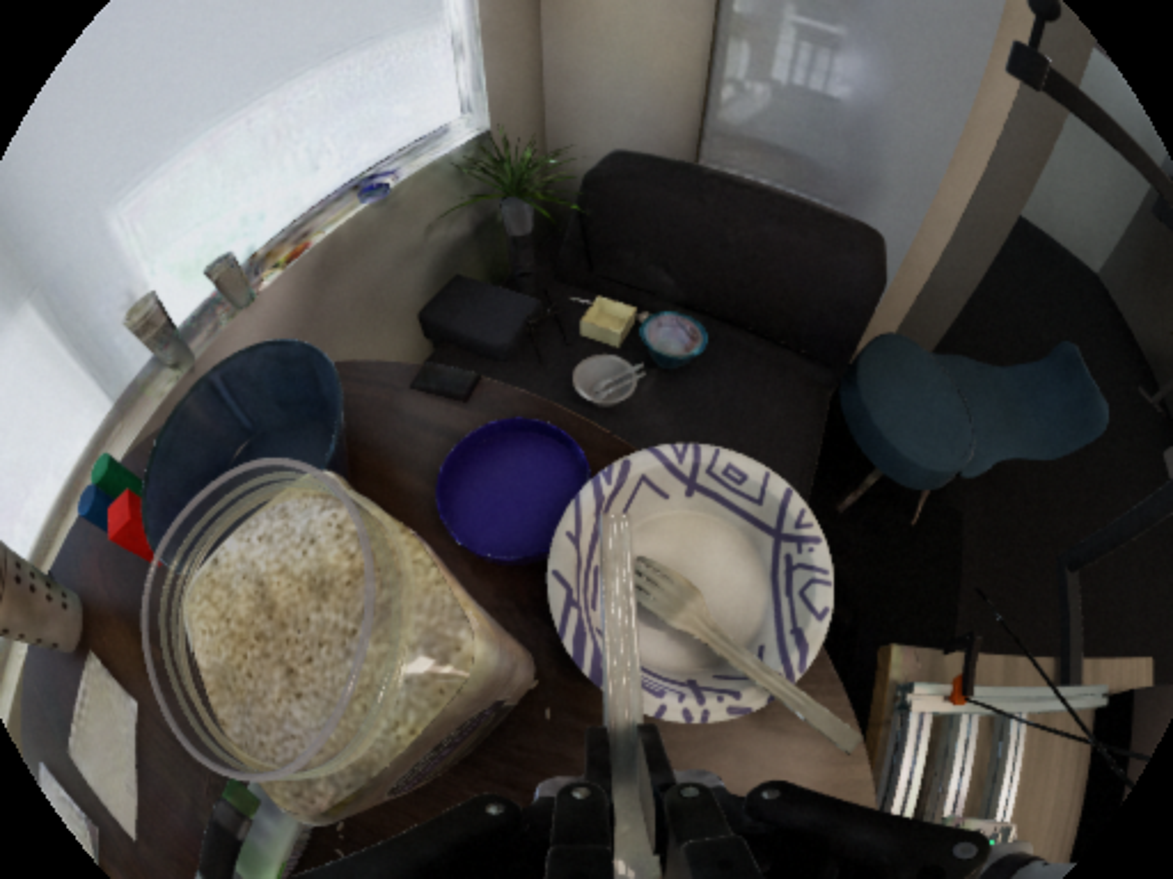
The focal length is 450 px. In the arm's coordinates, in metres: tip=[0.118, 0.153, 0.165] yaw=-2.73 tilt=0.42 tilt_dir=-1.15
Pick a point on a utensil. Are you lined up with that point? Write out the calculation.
Utensil: pixel (667, 603)
Spot straight below the gripper: (609, 729)
Gap right in the image ≈ 0.028 m
Gap up in the image ≈ 0.063 m
Image right, in the arm's axes = (cos(yaw), sin(yaw)) = (cos(-2.73), sin(-2.73)) = (-0.916, -0.400)
Image up, in the arm's axes = (-sin(yaw), cos(yaw)) = (0.400, -0.916)
Move = gap right · image right + gap up · image up = 0.028 · (-0.916, -0.400) + 0.063 · (0.400, -0.916) = (0.000, -0.069) m
Goal = tip + move = (0.118, 0.153) + (0.000, -0.069) = (0.118, 0.084) m
Length of the move = √(0.000² + (-0.069)²) = 0.069 m
Lined up (within 0.02 m)? 0.069 ≥ 0.02, so no
